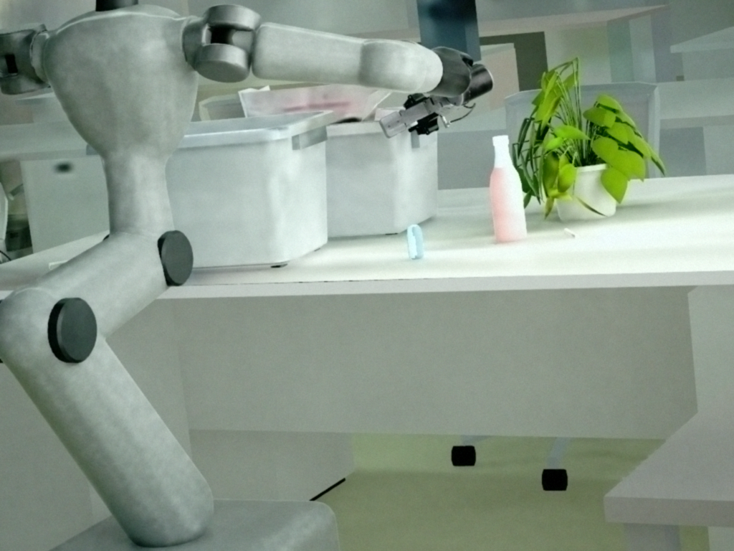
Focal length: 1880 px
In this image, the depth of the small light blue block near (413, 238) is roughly 3.56 meters.
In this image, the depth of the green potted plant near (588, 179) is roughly 3.77 meters.
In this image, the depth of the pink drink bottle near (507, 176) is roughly 3.62 meters.
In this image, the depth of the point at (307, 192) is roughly 3.72 meters.
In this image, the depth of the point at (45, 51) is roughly 3.45 meters.
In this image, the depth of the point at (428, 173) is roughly 4.02 meters.
